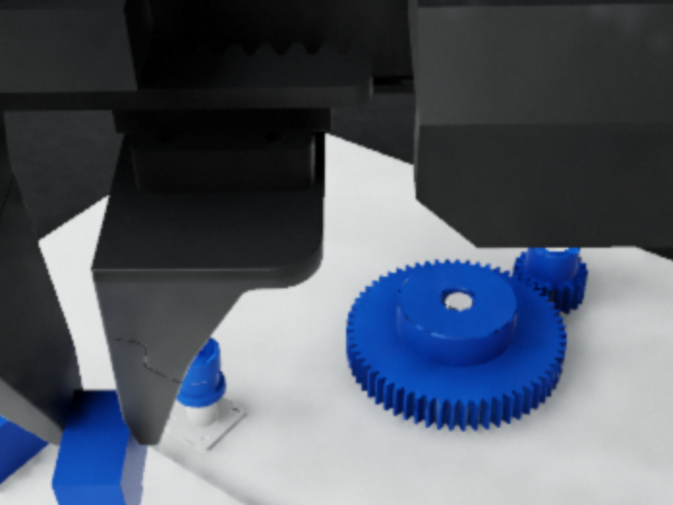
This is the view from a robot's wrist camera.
Of the point at (250, 339) and the blue block near (91, 430), which sits deeper in the scene?
Answer:
the point at (250, 339)
I need to know if the point at (99, 244) is closer than 5.5 centimetres to the camera. (yes/no)
Answer:
no
From the camera, how far is the point at (304, 287)?
Answer:
33.2 centimetres
What distance is the point at (548, 91) from the camera at?
Answer:
11.4 centimetres
